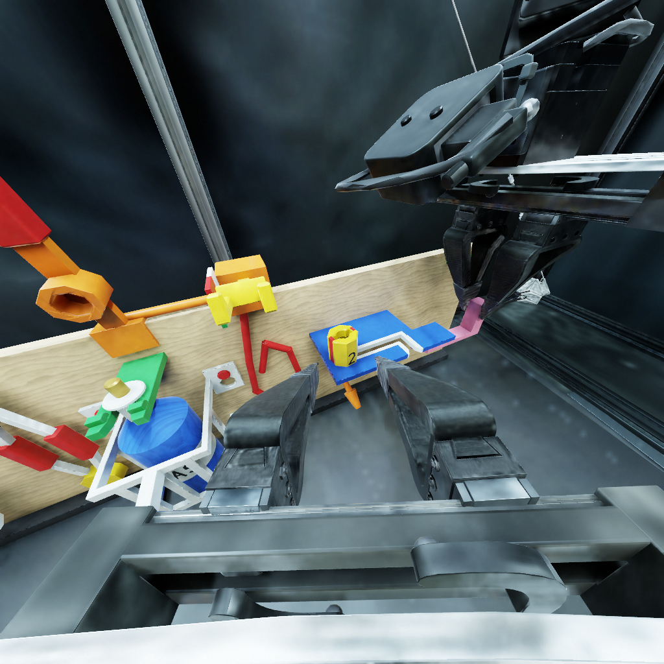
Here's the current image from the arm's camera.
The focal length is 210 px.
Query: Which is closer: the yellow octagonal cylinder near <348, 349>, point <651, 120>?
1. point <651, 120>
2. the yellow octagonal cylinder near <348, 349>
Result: 2
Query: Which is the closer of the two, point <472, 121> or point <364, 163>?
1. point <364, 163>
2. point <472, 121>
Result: 2
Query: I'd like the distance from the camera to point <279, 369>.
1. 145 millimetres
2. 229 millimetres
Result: 2
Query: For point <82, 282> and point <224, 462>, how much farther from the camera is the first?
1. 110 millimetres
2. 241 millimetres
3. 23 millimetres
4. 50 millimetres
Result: 4
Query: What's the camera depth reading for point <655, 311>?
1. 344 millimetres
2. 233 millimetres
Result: 1
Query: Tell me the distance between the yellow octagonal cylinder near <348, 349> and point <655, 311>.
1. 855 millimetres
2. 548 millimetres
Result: 2
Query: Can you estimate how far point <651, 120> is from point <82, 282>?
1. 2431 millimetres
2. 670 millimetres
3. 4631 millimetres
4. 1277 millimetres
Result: 2
